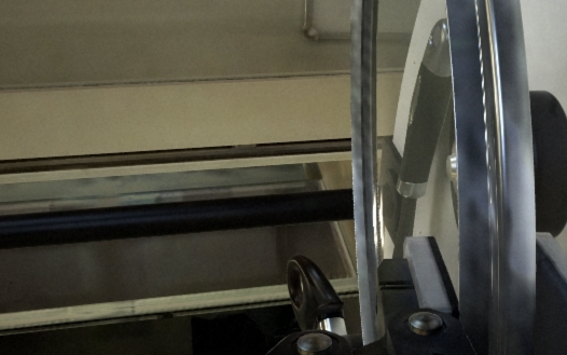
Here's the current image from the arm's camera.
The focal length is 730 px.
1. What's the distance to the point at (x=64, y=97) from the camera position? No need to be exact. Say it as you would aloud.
one hundred sixty-one centimetres
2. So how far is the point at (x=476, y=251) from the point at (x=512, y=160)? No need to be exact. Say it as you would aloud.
two centimetres
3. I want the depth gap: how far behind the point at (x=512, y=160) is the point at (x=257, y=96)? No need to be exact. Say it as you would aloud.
one hundred fifty-six centimetres
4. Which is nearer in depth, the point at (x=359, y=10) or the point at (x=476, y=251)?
the point at (x=476, y=251)
